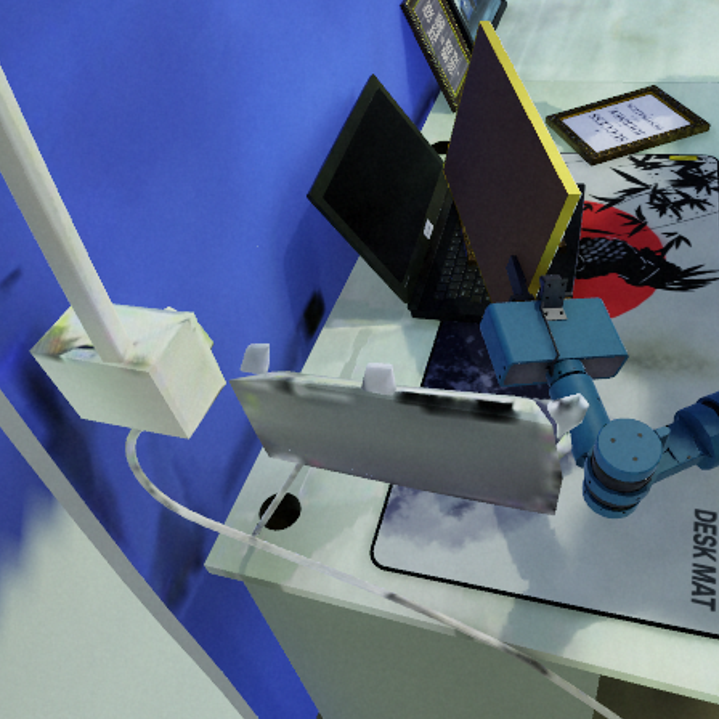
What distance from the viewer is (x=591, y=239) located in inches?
46.89

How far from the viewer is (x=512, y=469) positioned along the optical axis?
1.660ft

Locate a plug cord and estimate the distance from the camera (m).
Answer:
(446, 620), 0.772 m

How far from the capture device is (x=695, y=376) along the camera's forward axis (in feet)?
3.178

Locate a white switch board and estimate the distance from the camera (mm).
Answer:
(490, 469), 514 mm

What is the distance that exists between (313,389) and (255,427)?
0.294ft

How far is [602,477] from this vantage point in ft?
2.173

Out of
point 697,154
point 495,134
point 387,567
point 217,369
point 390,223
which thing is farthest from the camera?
point 697,154

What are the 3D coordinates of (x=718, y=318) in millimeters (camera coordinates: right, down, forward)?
(507, -58, 1031)

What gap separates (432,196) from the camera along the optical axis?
1.248m

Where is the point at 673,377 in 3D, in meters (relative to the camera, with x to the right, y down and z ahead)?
(0.417, 0.025, 0.973)

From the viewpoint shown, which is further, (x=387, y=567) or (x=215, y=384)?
(x=387, y=567)

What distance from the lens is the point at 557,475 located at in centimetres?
49.6

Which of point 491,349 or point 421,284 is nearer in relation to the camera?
point 491,349

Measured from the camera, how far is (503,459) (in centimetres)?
50.1

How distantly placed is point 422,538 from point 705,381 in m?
0.430

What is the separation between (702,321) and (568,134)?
52.7cm

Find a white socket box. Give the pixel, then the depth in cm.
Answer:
(169,358), 57.4 cm

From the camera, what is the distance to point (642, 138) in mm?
1342

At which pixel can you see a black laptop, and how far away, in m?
(421, 264), 1.162 m

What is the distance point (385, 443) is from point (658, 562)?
1.456 feet
